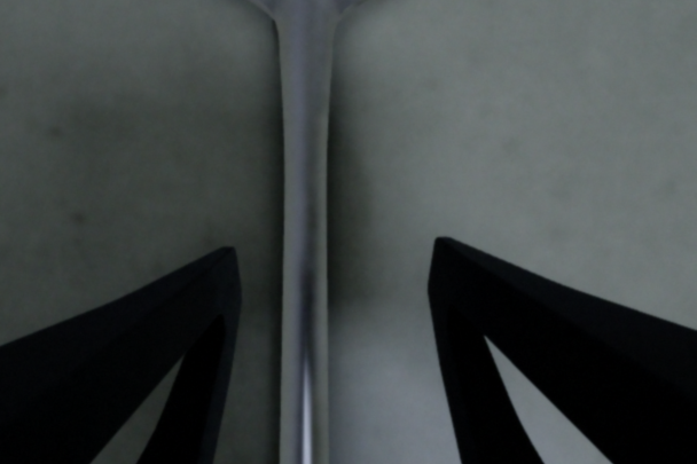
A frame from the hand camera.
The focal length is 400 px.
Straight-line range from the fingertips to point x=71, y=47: 4 inches.
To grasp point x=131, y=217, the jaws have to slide left.
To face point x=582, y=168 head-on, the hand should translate 3 inches right and 0 inches up.
